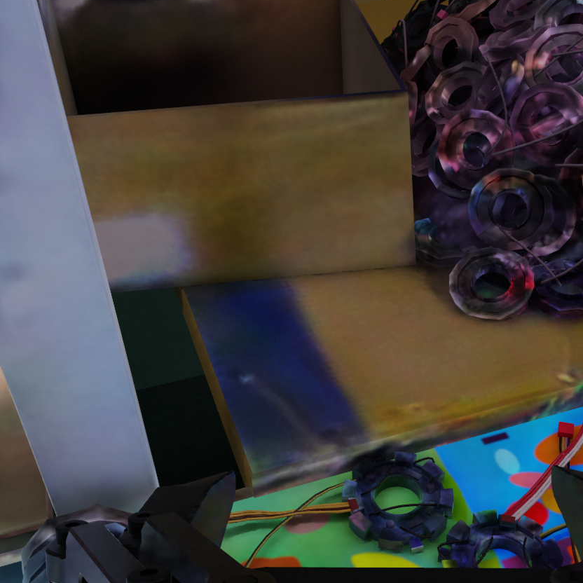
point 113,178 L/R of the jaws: left
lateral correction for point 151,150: left
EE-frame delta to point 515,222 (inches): right: 4.0 / up: 2.7 / forward: 15.2
